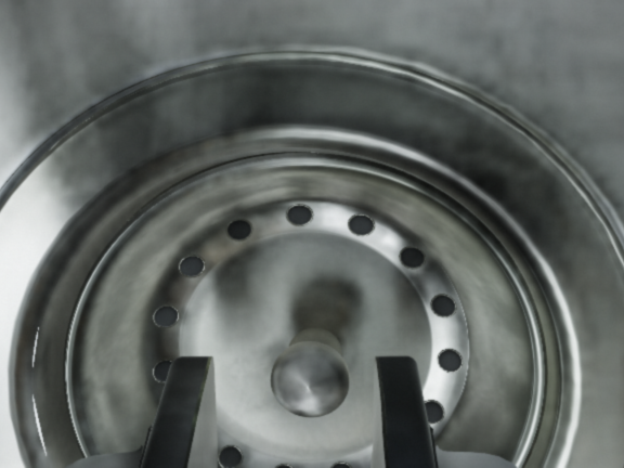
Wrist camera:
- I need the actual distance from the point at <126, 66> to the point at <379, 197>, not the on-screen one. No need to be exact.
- 2 in.
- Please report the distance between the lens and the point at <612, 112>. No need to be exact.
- 6 in.
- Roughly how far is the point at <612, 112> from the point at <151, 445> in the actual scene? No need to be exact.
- 3 in.
